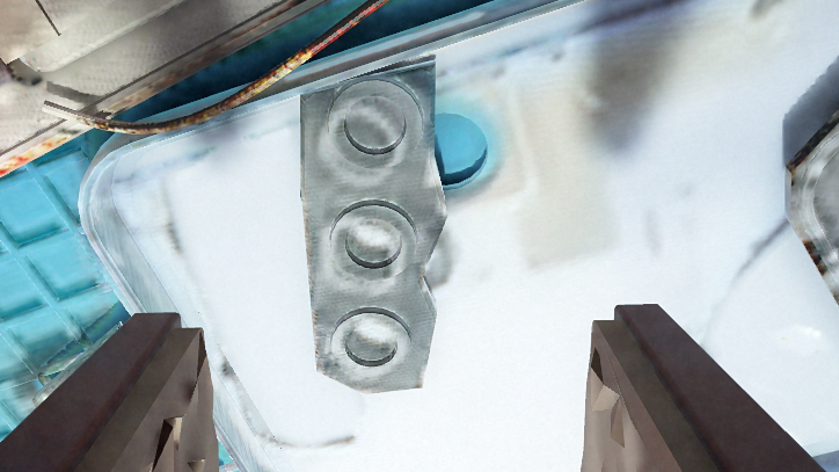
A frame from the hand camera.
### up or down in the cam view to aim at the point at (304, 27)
up

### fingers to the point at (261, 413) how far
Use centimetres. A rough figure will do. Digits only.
5

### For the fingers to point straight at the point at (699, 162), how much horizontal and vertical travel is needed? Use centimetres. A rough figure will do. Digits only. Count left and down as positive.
[-3, -2]

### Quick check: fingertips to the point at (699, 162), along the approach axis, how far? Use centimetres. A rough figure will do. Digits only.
3

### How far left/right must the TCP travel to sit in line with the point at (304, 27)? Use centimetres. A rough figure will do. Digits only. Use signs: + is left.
1

